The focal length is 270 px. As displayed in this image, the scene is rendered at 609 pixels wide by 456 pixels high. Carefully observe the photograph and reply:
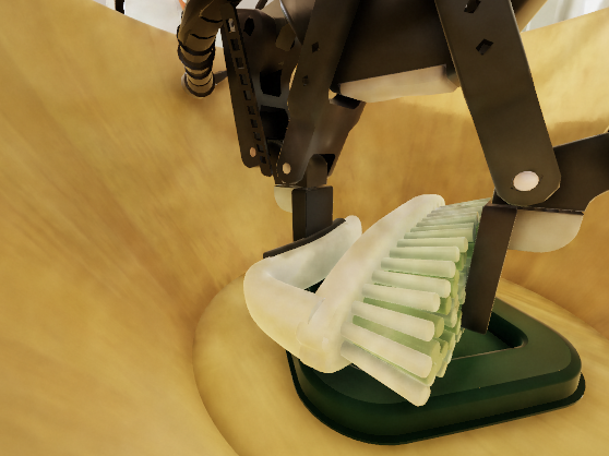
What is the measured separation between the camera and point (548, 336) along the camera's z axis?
0.087 metres

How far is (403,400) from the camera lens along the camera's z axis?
0.208 feet

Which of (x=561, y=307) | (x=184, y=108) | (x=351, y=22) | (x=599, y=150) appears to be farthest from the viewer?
(x=184, y=108)

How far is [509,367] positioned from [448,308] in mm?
34

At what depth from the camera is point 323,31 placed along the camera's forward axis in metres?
0.080

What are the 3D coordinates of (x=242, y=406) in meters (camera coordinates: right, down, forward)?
(-0.017, 0.048, 0.070)

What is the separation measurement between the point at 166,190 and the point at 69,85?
5.1 centimetres

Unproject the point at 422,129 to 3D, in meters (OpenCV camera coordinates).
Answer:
(0.084, -0.070, 0.201)

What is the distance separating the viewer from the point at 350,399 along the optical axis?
6.4 cm

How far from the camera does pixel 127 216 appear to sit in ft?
0.329

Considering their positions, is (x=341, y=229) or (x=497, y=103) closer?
(x=497, y=103)

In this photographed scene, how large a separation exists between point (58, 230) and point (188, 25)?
0.232 feet

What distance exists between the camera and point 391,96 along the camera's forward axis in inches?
3.70

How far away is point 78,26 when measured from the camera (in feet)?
0.384

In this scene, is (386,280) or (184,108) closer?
(386,280)

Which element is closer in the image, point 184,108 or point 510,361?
point 510,361

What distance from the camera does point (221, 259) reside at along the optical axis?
0.465 ft

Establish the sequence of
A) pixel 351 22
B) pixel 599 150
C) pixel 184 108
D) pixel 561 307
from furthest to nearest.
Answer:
pixel 184 108 > pixel 561 307 > pixel 351 22 > pixel 599 150

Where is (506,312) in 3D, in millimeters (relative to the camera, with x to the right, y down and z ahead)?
(73, 31, 100)

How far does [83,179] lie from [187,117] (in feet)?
0.276

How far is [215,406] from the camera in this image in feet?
0.228

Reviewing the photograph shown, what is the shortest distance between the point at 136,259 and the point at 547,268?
6.93 inches

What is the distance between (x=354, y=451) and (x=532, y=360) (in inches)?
2.23
